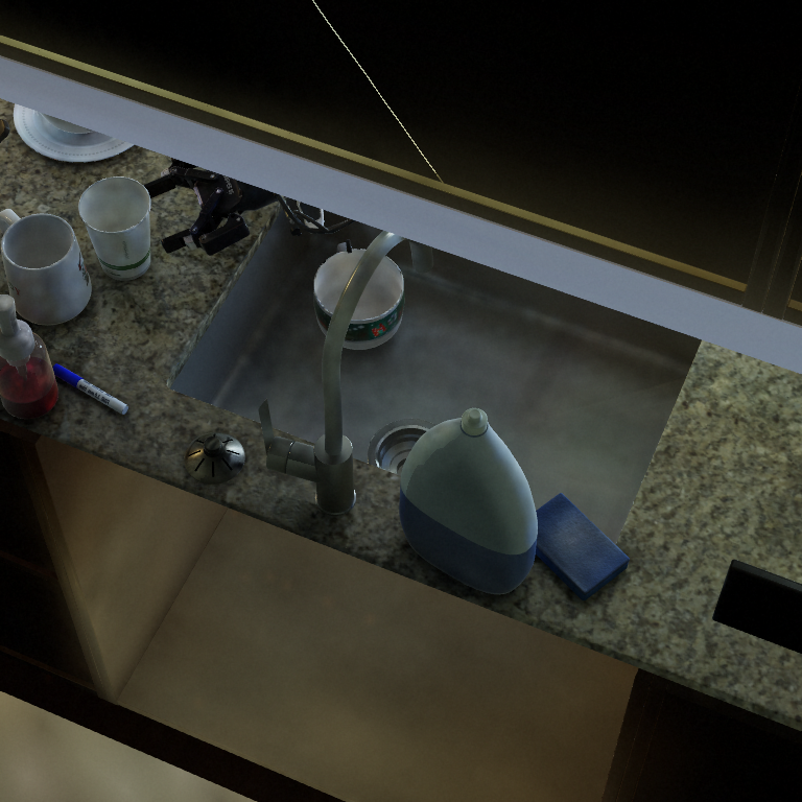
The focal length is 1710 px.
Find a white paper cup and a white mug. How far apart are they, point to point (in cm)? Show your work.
White paper cup: at (117, 210), depth ~ 210.3 cm
White mug: at (39, 276), depth ~ 199.3 cm
Offset across the image ~ 11.5 cm
Depth offset = 210.3 - 199.3 = 11.0 cm
Total distance = sqrt(offset across the image**2 + depth offset**2) = sqrt(11.5**2 + 11.0**2) = 15.9 cm
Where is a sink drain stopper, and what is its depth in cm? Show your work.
Pixel: (222, 462)
Edge pixels: (183, 458), (245, 458)
Span in the image = 245 - 183 = 62 px
True span ~ 7.1 cm
Distance = focal length * true span / span in the image = 1710 * 7.1 / 62 = 195.8 cm
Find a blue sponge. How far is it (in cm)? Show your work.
Pixel: (596, 561)
Edge pixels: (551, 569), (595, 525)
Span in the image = sqrt((595 - 551)**2 + (569 - 525)**2) = 62 px
True span ~ 7.1 cm
Distance = focal length * true span / span in the image = 1710 * 7.1 / 62 = 195.8 cm
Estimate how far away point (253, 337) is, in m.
2.273
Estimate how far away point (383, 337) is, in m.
2.228
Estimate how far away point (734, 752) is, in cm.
190.9
